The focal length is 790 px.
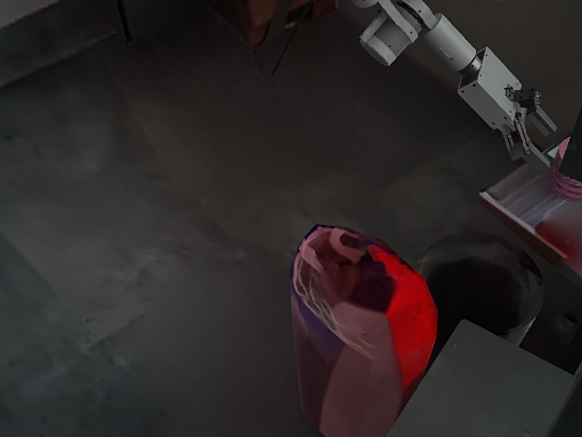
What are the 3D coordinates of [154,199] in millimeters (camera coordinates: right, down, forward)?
(-383, -54, 2207)

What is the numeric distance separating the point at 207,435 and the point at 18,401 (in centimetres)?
45.4

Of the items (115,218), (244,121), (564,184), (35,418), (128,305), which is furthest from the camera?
(244,121)

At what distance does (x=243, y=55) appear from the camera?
259.7 cm

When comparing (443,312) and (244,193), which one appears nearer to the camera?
(443,312)

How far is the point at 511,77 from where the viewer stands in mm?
1310

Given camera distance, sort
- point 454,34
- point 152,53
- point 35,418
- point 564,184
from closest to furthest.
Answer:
1. point 454,34
2. point 564,184
3. point 35,418
4. point 152,53

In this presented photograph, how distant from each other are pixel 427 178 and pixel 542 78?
1.321 feet

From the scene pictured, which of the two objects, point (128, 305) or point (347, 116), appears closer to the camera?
point (128, 305)

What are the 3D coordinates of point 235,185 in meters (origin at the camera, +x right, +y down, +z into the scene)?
(-0.157, -0.094, 2.235)

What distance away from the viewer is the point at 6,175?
89.58 inches

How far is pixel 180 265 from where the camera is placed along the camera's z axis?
2.06 meters

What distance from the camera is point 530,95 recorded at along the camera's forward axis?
1.27m

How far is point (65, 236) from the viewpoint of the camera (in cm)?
212.7

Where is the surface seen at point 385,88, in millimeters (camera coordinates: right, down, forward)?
(294, -407, 2481)

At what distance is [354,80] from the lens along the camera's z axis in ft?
8.23

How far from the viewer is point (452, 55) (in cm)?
124.1

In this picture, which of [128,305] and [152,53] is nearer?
[128,305]

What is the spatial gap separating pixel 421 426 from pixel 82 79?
1.71 m

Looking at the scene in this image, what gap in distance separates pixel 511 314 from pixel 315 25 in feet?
4.40

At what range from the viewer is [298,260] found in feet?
4.65

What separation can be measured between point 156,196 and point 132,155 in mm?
184

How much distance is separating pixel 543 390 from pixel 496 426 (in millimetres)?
110
